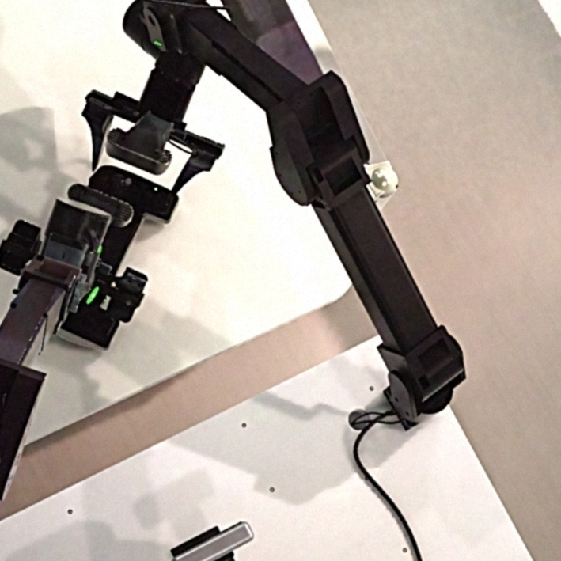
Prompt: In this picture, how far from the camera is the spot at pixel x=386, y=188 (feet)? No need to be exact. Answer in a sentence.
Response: By my estimate, the spot at pixel x=386, y=188 is 7 feet from the camera.

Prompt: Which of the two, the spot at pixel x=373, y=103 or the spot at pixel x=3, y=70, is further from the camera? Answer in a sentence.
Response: For the spot at pixel x=373, y=103 versus the spot at pixel x=3, y=70, the deeper object is the spot at pixel x=373, y=103.

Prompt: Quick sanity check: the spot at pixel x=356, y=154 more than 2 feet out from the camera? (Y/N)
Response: Y

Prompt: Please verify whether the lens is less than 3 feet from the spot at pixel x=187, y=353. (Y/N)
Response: N

